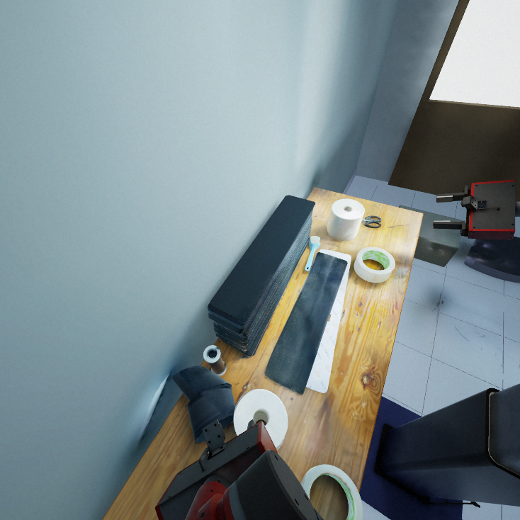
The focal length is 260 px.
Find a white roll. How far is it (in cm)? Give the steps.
Position in the image: (343, 209)
Opposite edges: (337, 240), (351, 199)
Span in pixels = √((351 - 337)² + (240 - 199)²) = 43 px
True span ≈ 14.3 cm
Depth = focal length · true span / span in pixels = 260 · 14.3 / 43 = 86.5 cm
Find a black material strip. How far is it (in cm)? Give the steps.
Position in the image: (287, 364)
Opposite edges: (289, 316), (325, 328)
Span in pixels = √((325 - 289)² + (328 - 316)²) = 38 px
True span ≈ 10.1 cm
Depth = focal length · true span / span in pixels = 260 · 10.1 / 38 = 69.1 cm
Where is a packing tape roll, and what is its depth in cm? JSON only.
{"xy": [309, 476], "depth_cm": 49.8}
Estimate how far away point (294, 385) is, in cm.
64.0
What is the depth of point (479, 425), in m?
0.606
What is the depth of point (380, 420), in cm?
122.5
